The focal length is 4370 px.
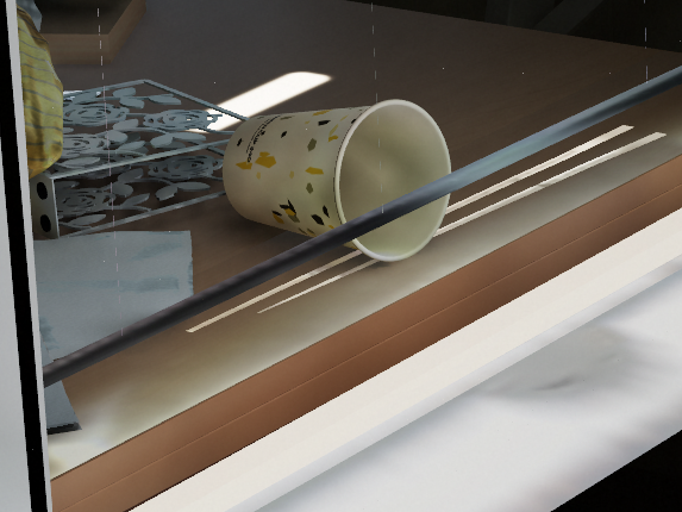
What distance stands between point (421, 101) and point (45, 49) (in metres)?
0.272

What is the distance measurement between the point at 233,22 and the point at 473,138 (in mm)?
313

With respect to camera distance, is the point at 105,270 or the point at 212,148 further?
the point at 212,148

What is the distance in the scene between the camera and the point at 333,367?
232.5 centimetres

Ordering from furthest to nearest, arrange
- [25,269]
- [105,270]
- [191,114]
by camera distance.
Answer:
[191,114]
[105,270]
[25,269]

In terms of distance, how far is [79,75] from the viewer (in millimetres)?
2791

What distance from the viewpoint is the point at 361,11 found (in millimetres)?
2901

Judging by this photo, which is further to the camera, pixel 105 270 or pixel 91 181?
pixel 91 181

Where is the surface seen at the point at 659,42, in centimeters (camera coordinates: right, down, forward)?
(26.3, -17.6, 360.3)

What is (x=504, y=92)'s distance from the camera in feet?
8.911

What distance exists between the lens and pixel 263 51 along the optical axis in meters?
2.823

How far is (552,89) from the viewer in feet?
8.911

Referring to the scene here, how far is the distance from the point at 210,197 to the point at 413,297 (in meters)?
0.189

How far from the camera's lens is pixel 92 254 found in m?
2.430

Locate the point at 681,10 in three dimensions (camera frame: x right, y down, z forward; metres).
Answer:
(0.279, -0.201, 3.581)

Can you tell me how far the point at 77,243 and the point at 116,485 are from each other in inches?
11.49

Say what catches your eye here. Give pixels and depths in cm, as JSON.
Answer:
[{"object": "openwork metal holder", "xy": [82, 154], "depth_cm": 249.8}]

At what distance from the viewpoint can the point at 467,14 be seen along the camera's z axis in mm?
3713
